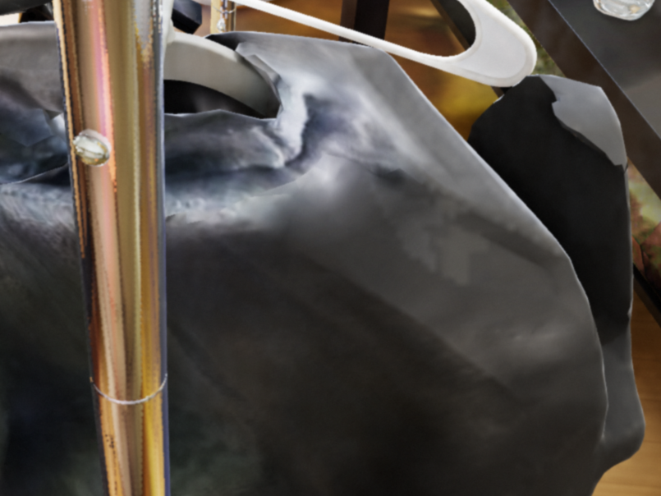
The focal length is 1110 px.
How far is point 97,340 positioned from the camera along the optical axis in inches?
13.83

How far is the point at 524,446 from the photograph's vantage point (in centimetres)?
61.7

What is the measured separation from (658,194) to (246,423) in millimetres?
529

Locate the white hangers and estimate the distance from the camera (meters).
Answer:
(493, 49), 0.633 meters

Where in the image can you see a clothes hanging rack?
(110, 126)

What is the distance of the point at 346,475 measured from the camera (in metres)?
0.601

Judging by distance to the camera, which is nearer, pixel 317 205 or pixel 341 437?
pixel 317 205

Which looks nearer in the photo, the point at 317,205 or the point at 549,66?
the point at 317,205

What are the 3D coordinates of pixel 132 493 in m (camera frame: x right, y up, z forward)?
(-0.074, -0.091, 0.419)

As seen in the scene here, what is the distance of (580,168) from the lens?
0.593m

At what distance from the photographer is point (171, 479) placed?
1.912 feet

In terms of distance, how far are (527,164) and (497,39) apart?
7.6 centimetres

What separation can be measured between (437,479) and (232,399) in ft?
0.479

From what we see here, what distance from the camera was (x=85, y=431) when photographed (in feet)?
1.856

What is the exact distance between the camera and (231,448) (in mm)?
579

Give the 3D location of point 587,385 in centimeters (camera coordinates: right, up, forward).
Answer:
(14.0, -7.5, 60.4)

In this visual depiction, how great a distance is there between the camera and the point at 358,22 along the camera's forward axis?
1.532 metres

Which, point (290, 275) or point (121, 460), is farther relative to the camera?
point (290, 275)

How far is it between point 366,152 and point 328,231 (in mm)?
37
